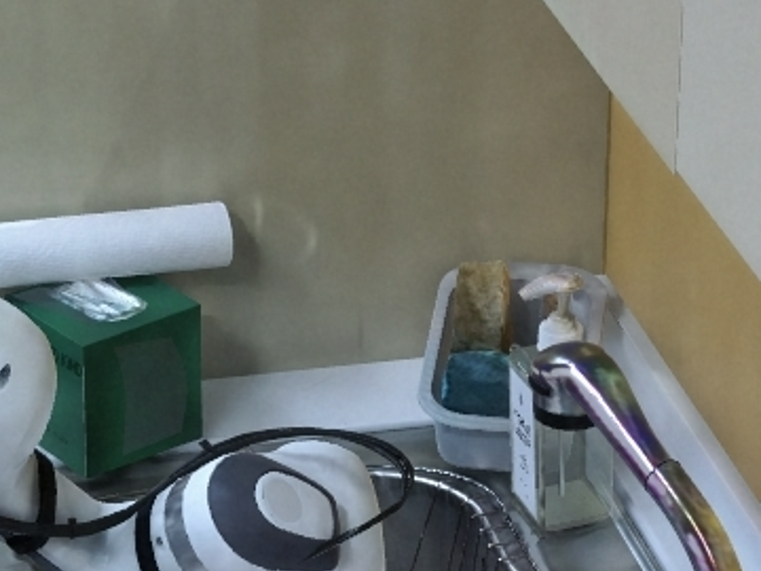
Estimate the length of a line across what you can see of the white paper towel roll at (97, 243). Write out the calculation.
True size ≈ 5.2 cm
Edges: (95, 213), (101, 277)
Apparent size = sqrt((101 - 95)^2 + (277 - 213)^2) = 64 px
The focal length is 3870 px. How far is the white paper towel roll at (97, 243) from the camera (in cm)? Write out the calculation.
Distance = focal length * true size / apparent size = 3870 * 5.2 / 64 = 314.4 cm
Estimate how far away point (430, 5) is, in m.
3.16
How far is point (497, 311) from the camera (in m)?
3.19
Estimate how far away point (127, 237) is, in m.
3.16
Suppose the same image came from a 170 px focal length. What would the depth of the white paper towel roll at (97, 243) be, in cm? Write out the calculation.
Distance = focal length * true size / apparent size = 170 * 5.2 / 64 = 13.8 cm
